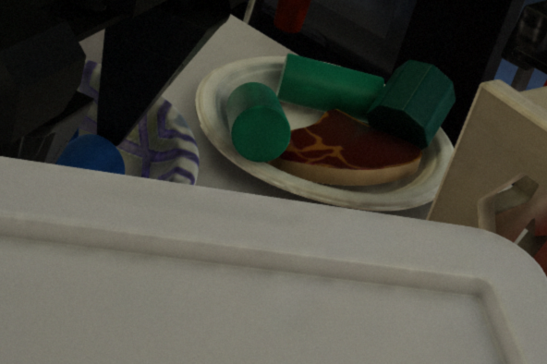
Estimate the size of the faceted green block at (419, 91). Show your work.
Real span ≈ 4.7 cm
Edge pixels: (393, 135), (435, 66)
Span in the image = sqrt((435 - 393)^2 + (135 - 66)^2) = 81 px
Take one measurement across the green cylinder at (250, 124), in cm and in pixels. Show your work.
Real span ≈ 2.9 cm
Edge pixels: (231, 134), (283, 110)
Span in the image = sqrt((283 - 231)^2 + (134 - 110)^2) = 57 px
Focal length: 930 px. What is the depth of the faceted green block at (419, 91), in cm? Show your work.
Distance from the camera = focal length * real span / span in the image = 930 * 4.7 / 81 = 54.0 cm
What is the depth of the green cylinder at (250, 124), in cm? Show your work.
Distance from the camera = focal length * real span / span in the image = 930 * 2.9 / 57 = 47.3 cm
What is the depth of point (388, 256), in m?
0.241
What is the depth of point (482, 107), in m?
0.322
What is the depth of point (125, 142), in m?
0.442
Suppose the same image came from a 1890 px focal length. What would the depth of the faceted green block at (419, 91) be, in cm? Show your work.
Distance from the camera = focal length * real span / span in the image = 1890 * 4.7 / 81 = 109.7 cm
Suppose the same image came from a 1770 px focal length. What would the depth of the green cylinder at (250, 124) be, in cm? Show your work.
Distance from the camera = focal length * real span / span in the image = 1770 * 2.9 / 57 = 90.1 cm
